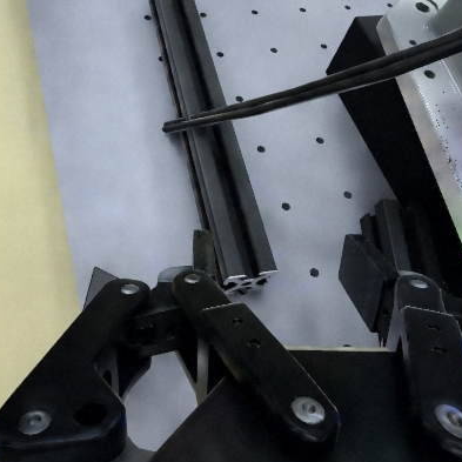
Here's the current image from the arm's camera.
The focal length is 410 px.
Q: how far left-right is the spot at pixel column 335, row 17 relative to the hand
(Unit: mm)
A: 76 millimeters right
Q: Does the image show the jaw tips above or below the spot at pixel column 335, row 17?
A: below
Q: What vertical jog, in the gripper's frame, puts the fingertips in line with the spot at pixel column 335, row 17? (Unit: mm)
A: 103 millimeters up
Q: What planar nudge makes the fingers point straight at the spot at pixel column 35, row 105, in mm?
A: 136 millimeters left; 46 millimeters up
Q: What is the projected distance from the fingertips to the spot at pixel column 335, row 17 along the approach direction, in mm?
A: ~216 millimeters
